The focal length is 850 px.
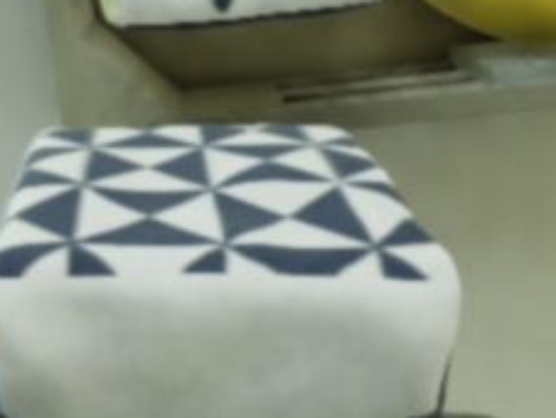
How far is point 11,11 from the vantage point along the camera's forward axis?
12.05 inches

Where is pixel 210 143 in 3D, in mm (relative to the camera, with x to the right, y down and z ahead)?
(-15, -14, 188)

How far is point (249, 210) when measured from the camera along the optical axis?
15.7 centimetres

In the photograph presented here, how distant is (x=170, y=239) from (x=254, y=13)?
0.359ft

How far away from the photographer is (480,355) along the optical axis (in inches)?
14.63

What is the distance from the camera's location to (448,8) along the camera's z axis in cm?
28.9

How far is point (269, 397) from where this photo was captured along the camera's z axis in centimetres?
14.4

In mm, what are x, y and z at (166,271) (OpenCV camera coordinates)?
(-18, 10, 136)

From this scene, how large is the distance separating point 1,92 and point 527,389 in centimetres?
25.1

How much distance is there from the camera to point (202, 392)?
0.142 metres

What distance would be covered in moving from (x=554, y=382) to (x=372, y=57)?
0.164 metres

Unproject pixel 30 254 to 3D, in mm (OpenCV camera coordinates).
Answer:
(-40, 7, 135)

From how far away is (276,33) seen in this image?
31.3 cm

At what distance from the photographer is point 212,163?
176 mm

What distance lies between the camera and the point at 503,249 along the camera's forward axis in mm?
356
